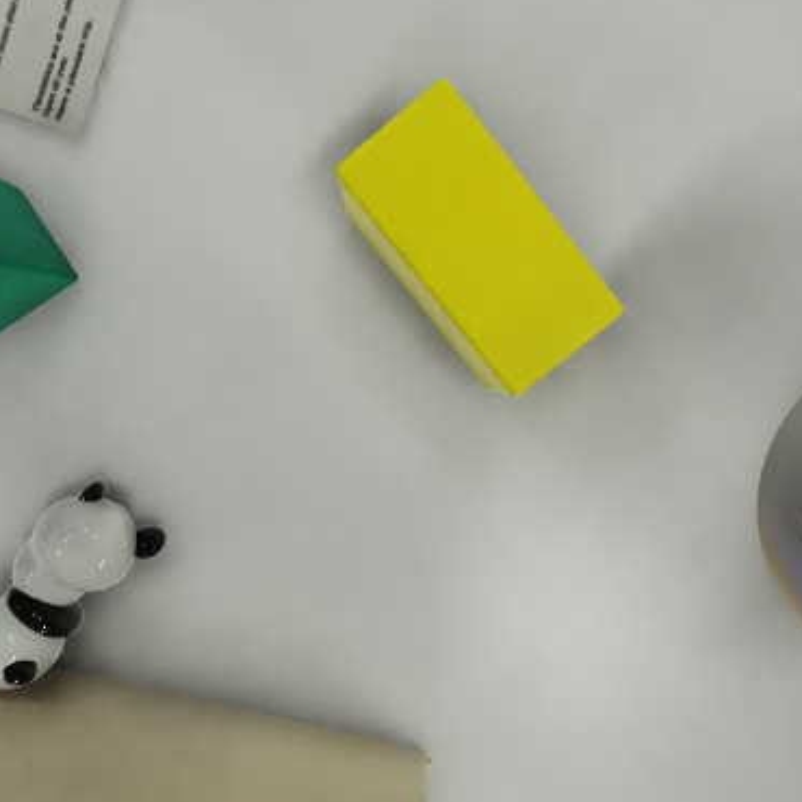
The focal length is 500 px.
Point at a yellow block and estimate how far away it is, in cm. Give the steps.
Location: (451, 178)
Edge pixels: (382, 128), (565, 357)
Size in the image = √((565 − 382)² + (357 − 128)²) = 293 px
Real size ≈ 5.8 cm
Distance = focal length × real size ÷ size in the image = 500 × 5.8 ÷ 293 = 9.9 cm
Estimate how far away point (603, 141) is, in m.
0.126
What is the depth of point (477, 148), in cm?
9.8
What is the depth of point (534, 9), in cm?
12.4
